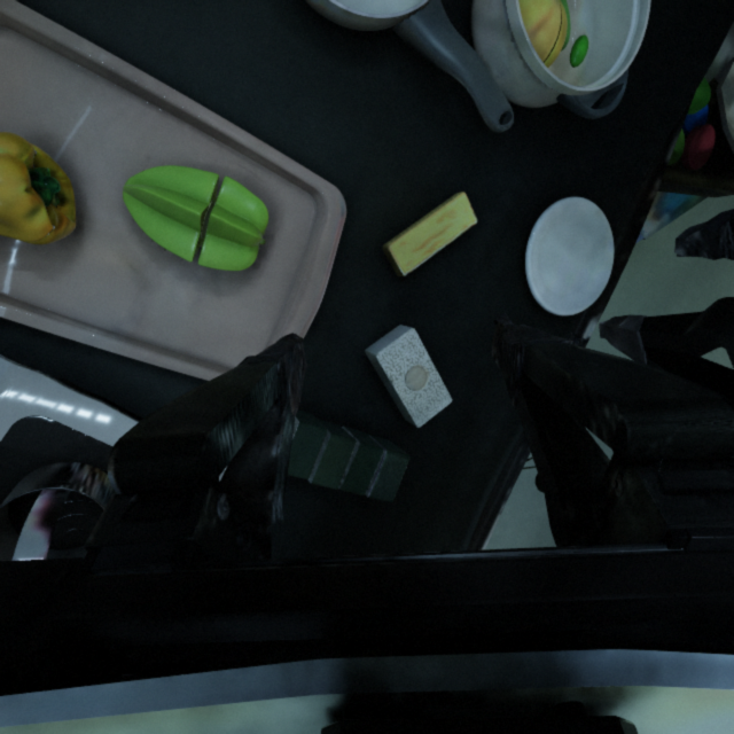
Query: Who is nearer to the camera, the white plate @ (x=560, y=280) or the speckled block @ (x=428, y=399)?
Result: The speckled block is closest.
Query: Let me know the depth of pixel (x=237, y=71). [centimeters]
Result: Somewhere near 25.9 cm.
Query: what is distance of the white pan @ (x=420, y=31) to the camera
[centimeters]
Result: The depth is 26.7 cm.
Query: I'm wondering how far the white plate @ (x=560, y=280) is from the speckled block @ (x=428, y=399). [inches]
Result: Around 6.6 in, point to point.
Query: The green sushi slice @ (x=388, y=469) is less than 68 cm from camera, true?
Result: yes
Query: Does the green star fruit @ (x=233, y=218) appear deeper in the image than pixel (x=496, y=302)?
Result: no
